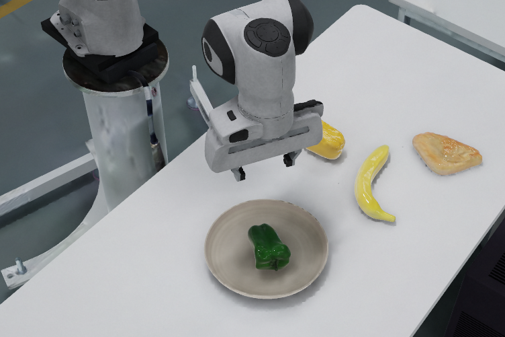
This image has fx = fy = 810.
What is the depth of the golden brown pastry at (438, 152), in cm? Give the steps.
Real span ≈ 13.4 cm
Edge pixels: (412, 141), (470, 167)
Span in pixels = √((470 − 412)² + (167 − 141)²) = 64 px
Distance = focal length × real span / span in pixels = 810 × 13.4 / 64 = 169.6 cm
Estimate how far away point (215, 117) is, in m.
1.27
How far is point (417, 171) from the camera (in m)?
1.68
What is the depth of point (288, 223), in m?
1.54
